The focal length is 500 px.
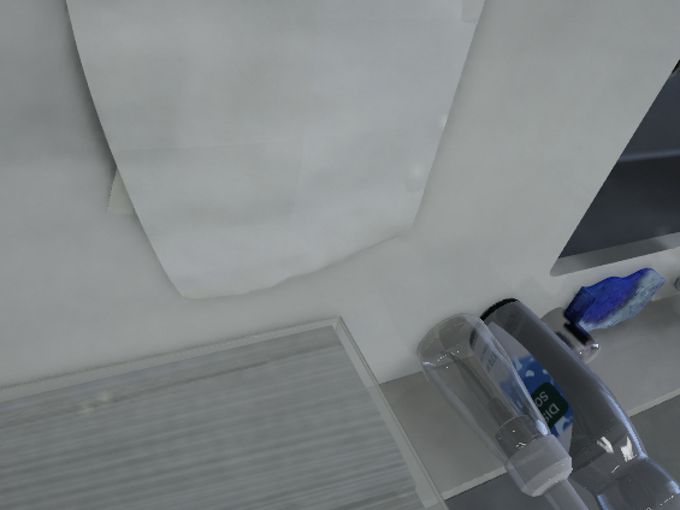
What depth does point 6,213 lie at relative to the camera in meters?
0.200

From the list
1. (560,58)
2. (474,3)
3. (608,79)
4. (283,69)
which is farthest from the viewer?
(608,79)

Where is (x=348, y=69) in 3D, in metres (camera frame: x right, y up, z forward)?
(0.004, 0.079, 0.210)

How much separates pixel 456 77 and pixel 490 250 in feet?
0.536

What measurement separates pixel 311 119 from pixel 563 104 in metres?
0.171

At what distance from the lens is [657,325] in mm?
576

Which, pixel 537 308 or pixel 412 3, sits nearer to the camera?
pixel 412 3

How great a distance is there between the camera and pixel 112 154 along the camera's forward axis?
19.4cm

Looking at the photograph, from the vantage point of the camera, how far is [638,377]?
508 millimetres

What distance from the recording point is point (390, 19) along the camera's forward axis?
205 millimetres

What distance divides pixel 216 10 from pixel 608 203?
0.539 meters

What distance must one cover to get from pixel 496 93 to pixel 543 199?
11.8cm

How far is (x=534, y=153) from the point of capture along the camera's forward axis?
318 mm

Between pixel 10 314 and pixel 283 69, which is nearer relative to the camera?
pixel 283 69

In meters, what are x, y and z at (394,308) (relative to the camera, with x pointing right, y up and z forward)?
(0.040, -0.040, 0.370)

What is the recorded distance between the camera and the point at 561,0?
0.246m

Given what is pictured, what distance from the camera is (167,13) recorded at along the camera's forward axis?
171 mm
